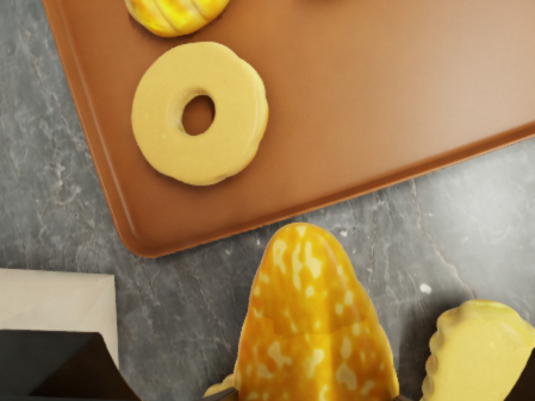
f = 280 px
[request] is the ring shaped donut located at column 248, row 101 over 65 mm wide
[reply] yes
[request] What depth would a depth sensor at the camera report for the ring shaped donut located at column 248, row 101?
[reply] 192 mm
